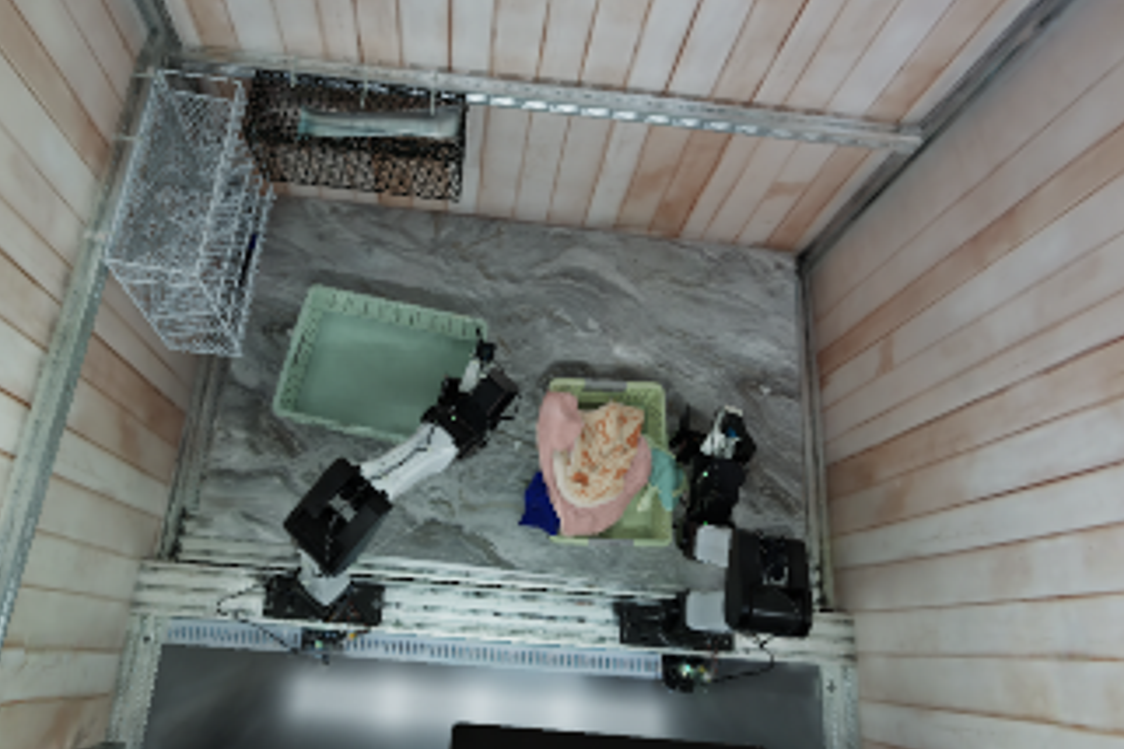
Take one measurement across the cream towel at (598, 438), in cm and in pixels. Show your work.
Actual span ≈ 19.3 cm
Opposite edges: (574, 507), (612, 402)
Span in pixels = √((612 − 574)² + (507 − 402)²) = 112 px
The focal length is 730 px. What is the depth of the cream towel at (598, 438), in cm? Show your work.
Distance = focal length × actual span / span in pixels = 730 × 19.3 / 112 = 125.8 cm
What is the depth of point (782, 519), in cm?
134.3
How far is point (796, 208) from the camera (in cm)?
141.7
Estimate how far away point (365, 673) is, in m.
1.218
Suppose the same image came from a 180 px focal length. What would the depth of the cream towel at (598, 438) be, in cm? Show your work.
Distance = focal length × actual span / span in pixels = 180 × 19.3 / 112 = 31.0 cm
